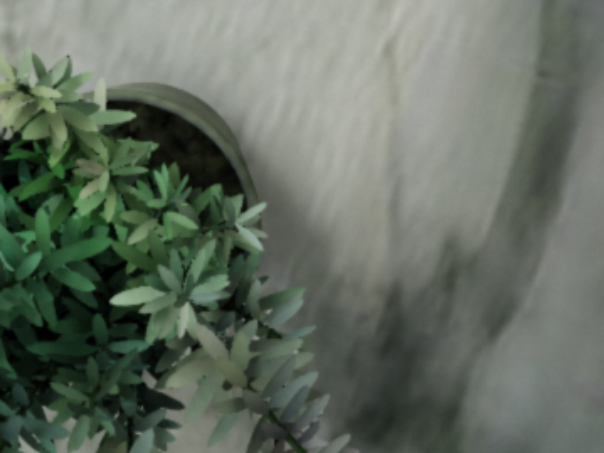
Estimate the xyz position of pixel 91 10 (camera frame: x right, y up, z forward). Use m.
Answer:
(-0.057, 0.059, 0.334)

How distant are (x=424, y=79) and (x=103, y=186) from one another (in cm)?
12.9

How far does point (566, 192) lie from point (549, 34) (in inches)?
1.78

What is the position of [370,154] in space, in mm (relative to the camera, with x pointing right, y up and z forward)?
(19, 20, 345)

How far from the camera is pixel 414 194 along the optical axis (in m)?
0.35

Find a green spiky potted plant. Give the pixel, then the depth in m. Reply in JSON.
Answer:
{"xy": [170, 233], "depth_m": 0.237}

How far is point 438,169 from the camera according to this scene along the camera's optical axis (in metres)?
0.35

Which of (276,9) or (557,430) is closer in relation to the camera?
(276,9)

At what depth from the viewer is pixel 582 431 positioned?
368 millimetres

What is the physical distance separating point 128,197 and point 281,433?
2.70 inches

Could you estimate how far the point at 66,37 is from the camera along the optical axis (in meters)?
0.34

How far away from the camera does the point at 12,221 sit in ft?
0.85

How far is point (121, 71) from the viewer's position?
339 mm

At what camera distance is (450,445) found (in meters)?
0.37

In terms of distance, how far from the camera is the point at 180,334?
218 millimetres

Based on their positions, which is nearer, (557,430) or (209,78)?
(209,78)

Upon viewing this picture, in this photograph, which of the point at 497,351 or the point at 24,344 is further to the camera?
the point at 497,351
